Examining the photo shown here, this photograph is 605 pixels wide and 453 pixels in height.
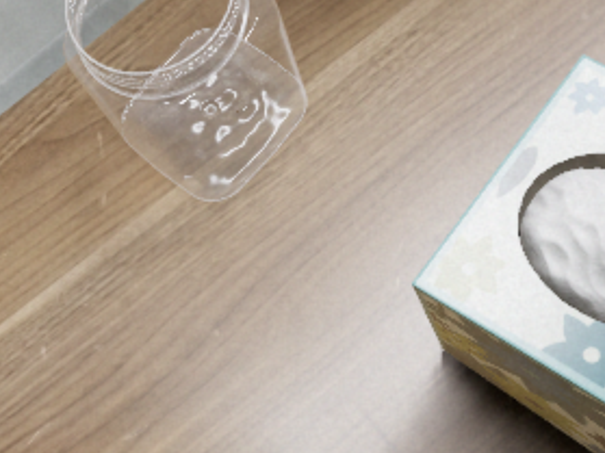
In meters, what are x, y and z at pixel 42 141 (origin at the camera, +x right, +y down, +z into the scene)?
(-0.144, -0.047, 0.657)

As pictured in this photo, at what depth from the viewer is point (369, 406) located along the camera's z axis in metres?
0.58

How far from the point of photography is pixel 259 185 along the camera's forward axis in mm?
628

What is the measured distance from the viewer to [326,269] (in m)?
0.61

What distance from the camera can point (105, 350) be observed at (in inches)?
24.05

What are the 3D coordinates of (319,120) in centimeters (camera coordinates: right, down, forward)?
(0.8, -5.5, 63.4)

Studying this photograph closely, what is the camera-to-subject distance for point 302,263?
610mm

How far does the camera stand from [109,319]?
0.62 metres

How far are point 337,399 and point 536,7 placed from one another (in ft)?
0.74

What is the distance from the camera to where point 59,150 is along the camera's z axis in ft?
2.14

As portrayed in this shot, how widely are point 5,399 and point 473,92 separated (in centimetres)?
28.8

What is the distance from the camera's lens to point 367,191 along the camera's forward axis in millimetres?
617

